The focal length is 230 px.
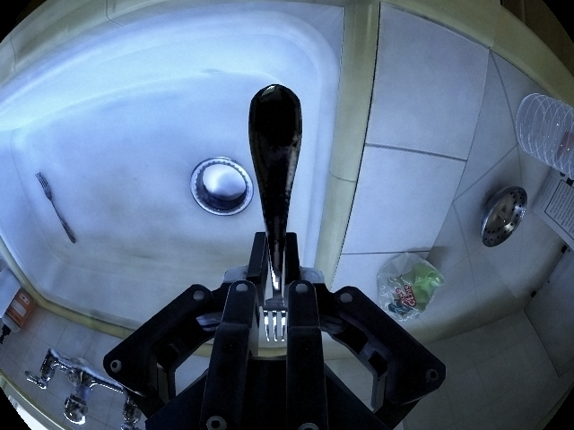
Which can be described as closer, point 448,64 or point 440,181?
point 448,64

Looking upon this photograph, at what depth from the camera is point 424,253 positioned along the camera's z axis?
22.6 cm

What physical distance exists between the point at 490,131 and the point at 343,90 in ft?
0.49

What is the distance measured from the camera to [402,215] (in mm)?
195

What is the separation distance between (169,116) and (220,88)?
0.09 m

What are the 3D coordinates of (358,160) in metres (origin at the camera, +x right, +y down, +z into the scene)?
(0.054, -0.041, 0.167)

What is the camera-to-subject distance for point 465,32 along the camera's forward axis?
100 millimetres

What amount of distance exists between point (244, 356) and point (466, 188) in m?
0.24

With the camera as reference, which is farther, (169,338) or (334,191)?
(334,191)

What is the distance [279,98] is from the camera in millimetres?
88

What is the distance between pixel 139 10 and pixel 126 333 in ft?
1.76

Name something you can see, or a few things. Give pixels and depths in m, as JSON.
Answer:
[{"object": "sink strainer", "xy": [503, 217], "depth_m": 0.172}, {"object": "metal utensil", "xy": [66, 228], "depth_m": 0.397}, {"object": "snack wrapper", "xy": [409, 296], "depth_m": 0.225}]

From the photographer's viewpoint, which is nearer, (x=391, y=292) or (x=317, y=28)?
(x=317, y=28)

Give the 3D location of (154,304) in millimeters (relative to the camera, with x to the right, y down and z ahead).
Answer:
(-279, 188, 406)

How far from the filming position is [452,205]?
192 millimetres

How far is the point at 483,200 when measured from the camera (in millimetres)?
188

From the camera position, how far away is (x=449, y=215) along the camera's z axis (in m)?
0.20

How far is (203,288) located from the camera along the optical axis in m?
0.09
